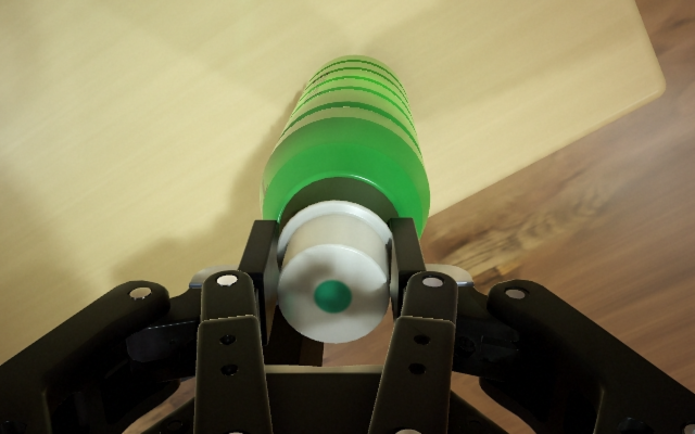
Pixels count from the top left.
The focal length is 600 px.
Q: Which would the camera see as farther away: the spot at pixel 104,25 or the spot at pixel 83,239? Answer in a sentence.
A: The spot at pixel 83,239, it's more distant.
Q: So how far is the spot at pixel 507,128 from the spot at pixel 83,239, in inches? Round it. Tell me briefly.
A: Somewhere around 12in.
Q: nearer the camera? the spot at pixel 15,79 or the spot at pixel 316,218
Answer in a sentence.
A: The closer one is the spot at pixel 316,218.
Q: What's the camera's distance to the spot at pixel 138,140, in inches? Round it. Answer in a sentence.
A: That's 15in.
